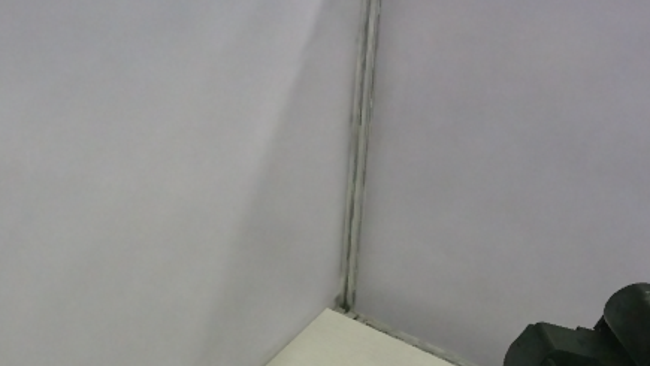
Which is at a greater distance from the camera, point (534, 332) or point (325, 335)?
=> In this photo, of point (534, 332) and point (325, 335), the more distant one is point (325, 335).
What's the range from the camera to point (363, 172)?
=> The depth at point (363, 172) is 121 cm.
Tell me which of point (348, 304) and point (623, 295) is more distant from the lens.
=> From the camera's viewpoint, the farther of point (348, 304) and point (623, 295) is point (348, 304).
I need to know if point (347, 363) is closer than 70 cm to the camera.
=> no
Point (399, 347) and point (623, 295): distance?
=> The distance separating point (399, 347) and point (623, 295) is roughly 73 cm.
From the camera, how far is point (399, 347)?
=> Measured from the camera, point (399, 347) is 120 cm away.
Taking depth into account, what's the distance between point (363, 172) and point (348, 304)?
=> Measured point to point, point (363, 172) and point (348, 304) are 33 cm apart.
Please give distance of point (534, 332) from point (325, 335).
=> The estimated distance from point (325, 335) to point (534, 332) is 76 cm.
